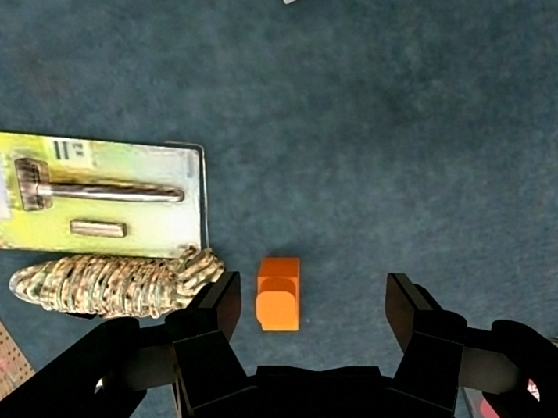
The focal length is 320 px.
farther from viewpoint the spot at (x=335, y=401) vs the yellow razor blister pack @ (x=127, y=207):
the yellow razor blister pack @ (x=127, y=207)
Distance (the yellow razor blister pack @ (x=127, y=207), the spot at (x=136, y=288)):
0.07 metres
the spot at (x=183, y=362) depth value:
0.07 metres
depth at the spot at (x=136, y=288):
0.25 metres
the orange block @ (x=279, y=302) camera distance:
0.23 metres
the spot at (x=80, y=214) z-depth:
0.28 metres
